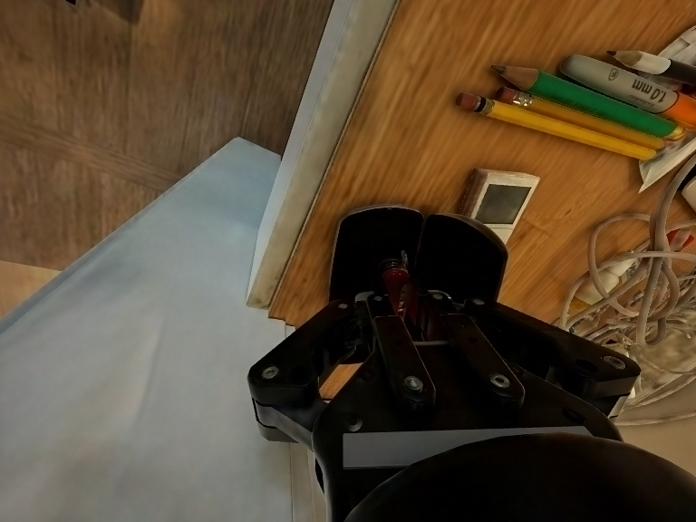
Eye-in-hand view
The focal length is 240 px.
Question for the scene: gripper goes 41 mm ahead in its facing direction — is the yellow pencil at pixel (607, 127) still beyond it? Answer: No
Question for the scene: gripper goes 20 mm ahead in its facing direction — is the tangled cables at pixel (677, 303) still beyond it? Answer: Yes
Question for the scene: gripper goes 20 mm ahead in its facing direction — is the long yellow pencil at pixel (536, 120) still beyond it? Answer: No
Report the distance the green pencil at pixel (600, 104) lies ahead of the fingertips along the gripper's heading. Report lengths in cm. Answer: Looking down the gripper's axis, the fingertips are behind the green pencil at pixel (600, 104) by 1.3 cm.
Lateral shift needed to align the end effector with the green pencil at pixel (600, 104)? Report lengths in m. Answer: To line the gripper up with the green pencil at pixel (600, 104), it needs to move 0.121 m to the right.
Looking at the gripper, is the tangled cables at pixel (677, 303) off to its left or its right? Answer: The tangled cables at pixel (677, 303) is positioned to the gripper's right.
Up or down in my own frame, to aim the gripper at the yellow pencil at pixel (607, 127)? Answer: In gripper coordinates, the vertical direction toward the yellow pencil at pixel (607, 127) is up.
